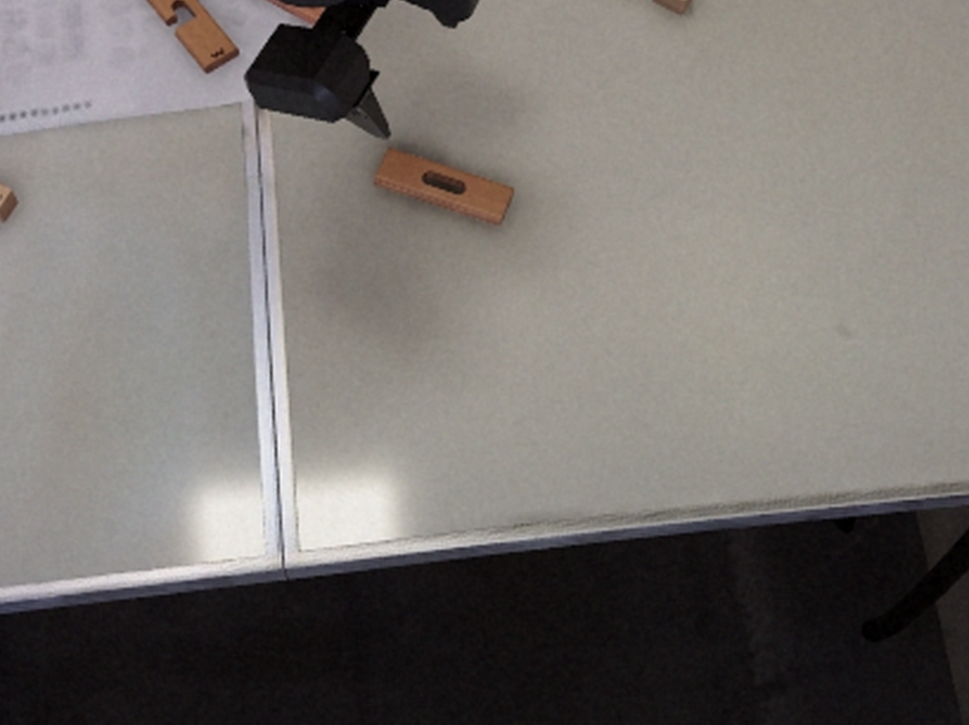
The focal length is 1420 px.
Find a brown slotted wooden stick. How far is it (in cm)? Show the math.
Pixel: (486, 204)
Edge pixels: (381, 165), (509, 208)
Size in the image = sqrt((509 - 381)**2 + (208 - 165)**2) = 135 px
Real size ~ 9.0 cm
Depth = focal length * real size / size in the image = 1420 * 9.0 / 135 = 94.7 cm
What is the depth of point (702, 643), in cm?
151.3
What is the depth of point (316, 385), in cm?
88.6
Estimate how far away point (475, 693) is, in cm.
149.1
